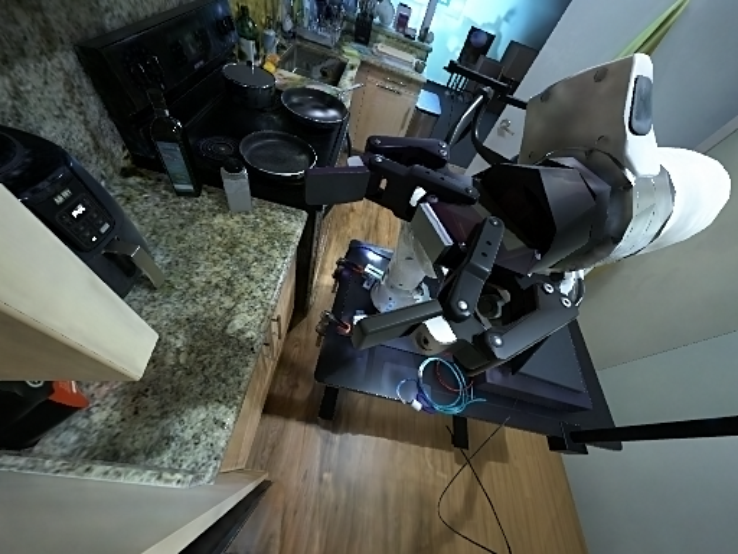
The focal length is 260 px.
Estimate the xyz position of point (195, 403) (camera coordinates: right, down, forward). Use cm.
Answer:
(-38.2, 27.8, 57.6)

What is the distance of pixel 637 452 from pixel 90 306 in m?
2.042

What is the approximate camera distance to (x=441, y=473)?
4.680 ft

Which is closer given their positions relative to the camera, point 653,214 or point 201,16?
point 653,214

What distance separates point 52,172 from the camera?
1.464ft

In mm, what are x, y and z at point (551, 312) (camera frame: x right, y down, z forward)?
(83, 16, 120)

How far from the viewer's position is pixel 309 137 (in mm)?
1181

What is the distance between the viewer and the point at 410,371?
2.820ft

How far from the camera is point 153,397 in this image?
0.563 metres

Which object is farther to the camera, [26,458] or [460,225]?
[26,458]

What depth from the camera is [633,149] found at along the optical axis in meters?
0.151

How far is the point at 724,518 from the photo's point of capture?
0.997 metres

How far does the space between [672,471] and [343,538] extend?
1.495 metres

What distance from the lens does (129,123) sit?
785 mm

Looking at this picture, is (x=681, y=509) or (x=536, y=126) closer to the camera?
(x=536, y=126)

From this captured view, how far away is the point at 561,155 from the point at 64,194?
0.723 metres

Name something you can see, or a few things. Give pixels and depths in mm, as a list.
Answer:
- pot (250, 100): 1137 mm
- black frying pan (286, 163): 1014 mm
- air fryer (123, 251): 557 mm
- dark oil bottle (167, 139): 724 mm
